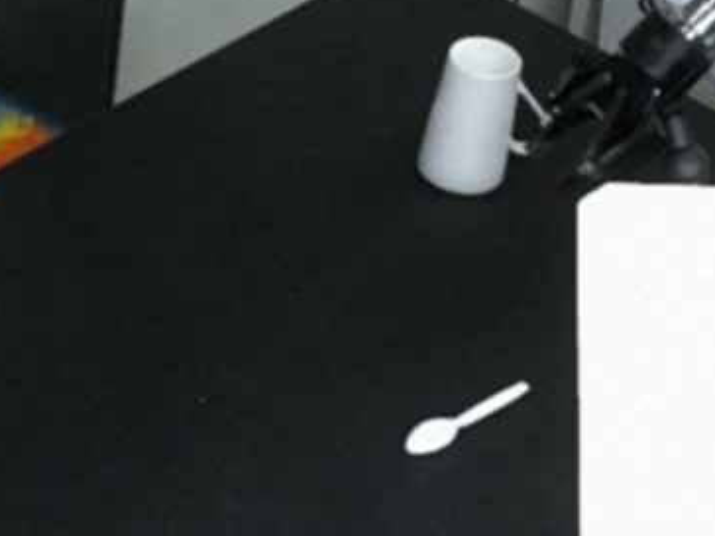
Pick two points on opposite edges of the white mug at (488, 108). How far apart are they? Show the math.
True size ≈ 14.5 cm
Endpoints: (462, 194), (508, 46)
Size in the image = √((508 - 462)² + (194 - 46)²) = 155 px
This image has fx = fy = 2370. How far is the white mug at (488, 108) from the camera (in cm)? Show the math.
Distance = focal length × true size / size in the image = 2370 × 14.5 / 155 = 221.7 cm
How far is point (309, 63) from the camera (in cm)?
239.3
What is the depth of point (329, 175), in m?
2.255
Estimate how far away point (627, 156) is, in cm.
207.1
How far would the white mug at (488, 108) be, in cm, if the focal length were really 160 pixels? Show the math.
Distance = focal length × true size / size in the image = 160 × 14.5 / 155 = 15.0 cm
